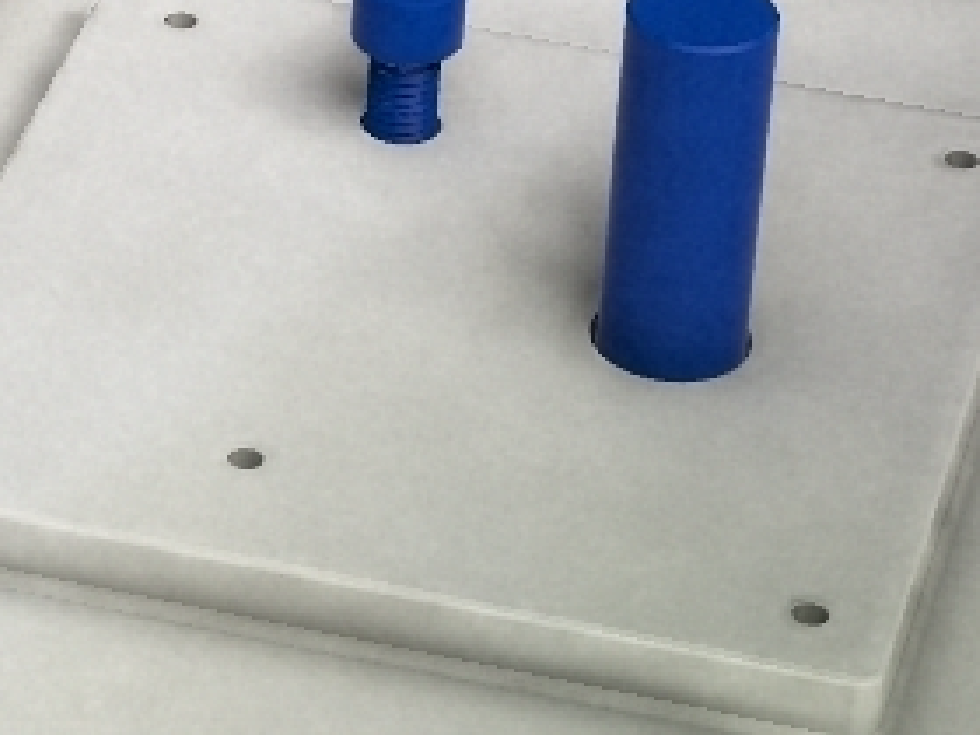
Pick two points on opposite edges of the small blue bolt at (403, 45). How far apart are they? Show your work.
True size ≈ 1.2 cm
Opposite edges: (353, 41), (458, 50)
Size in the image = sqrt((458 - 353)^2 + (50 - 41)^2) = 105 px
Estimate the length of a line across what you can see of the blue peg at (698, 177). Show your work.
True size ≈ 1.6 cm
Opposite edges: (613, 169), (762, 184)
Size in the image = sqrt((762 - 613)^2 + (184 - 169)^2) = 150 px
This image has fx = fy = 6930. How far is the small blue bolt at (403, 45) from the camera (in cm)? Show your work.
Distance = focal length * true size / size in the image = 6930 * 1.2 / 105 = 79.2 cm
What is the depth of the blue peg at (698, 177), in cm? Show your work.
Distance = focal length * true size / size in the image = 6930 * 1.6 / 150 = 73.9 cm
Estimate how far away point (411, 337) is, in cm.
74.1
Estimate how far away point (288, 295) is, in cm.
74.8
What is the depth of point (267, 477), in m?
0.718
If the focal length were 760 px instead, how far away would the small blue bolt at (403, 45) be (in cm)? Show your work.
Distance = focal length * true size / size in the image = 760 * 1.2 / 105 = 8.7 cm
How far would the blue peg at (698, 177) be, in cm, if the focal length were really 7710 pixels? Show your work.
Distance = focal length * true size / size in the image = 7710 * 1.6 / 150 = 82.2 cm
